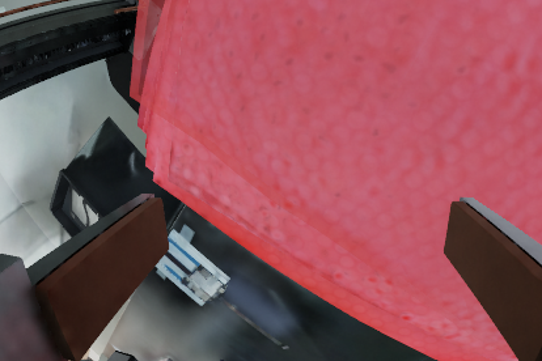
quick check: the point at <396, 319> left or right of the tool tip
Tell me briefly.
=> Right, that's it.
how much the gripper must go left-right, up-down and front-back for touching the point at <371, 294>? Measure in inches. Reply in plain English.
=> To get to the point at <371, 294>: 1.4 inches right, 3.0 inches down and 3.2 inches forward.
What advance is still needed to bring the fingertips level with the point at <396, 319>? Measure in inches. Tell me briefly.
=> About 3.5 inches along the axis.
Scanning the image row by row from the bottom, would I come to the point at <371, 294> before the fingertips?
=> Yes.
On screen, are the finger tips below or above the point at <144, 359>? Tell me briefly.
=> The finger tips appear above the point at <144, 359> in the camera image.
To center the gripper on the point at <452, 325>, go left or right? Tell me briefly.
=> Easy: right.
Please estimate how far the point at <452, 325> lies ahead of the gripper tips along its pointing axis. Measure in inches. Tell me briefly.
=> About 2.7 inches along the axis.
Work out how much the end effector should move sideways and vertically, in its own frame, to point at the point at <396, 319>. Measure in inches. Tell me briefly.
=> Move the gripper 2.1 inches right and 4.0 inches down.
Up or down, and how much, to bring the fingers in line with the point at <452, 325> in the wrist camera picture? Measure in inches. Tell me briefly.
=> Should be 3.7 inches down.
